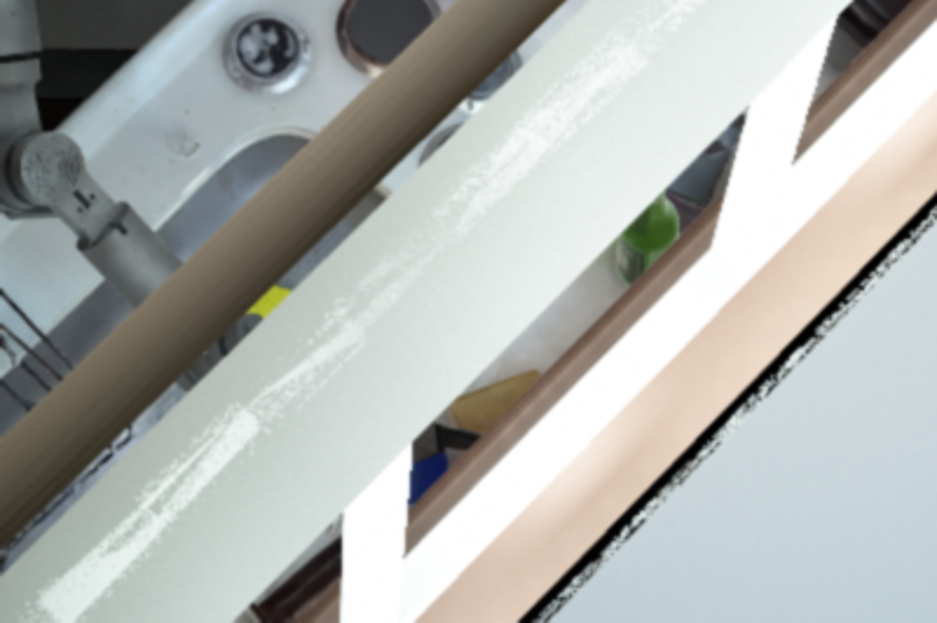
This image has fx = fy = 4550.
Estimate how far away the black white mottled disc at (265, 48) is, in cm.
455.0
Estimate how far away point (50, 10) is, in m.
5.025
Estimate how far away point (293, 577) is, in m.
4.377
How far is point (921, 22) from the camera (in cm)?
427.2
